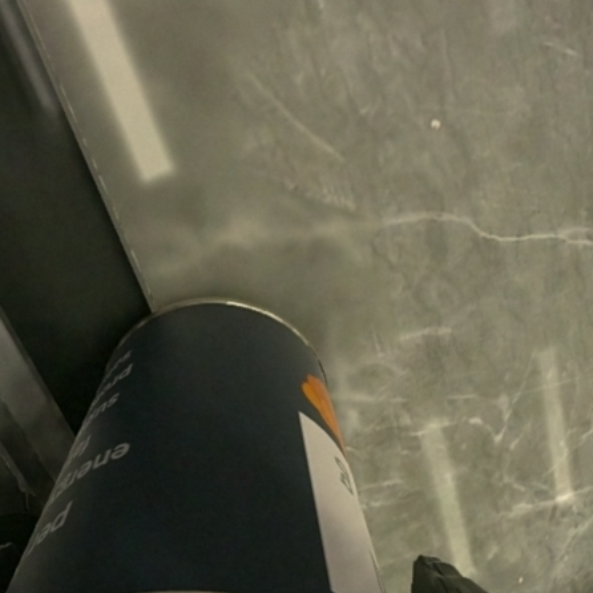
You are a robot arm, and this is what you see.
(1) Please compare point (x=415, y=278) and point (x=287, y=228) and say which is nearer to the camera.
Solution: Point (x=287, y=228).
(2) Farther one, point (x=388, y=387) or point (x=53, y=241)?
Solution: Farther: point (x=388, y=387)
(3) whether point (x=226, y=343) is farther from the viewer than point (x=118, y=237)
Solution: No
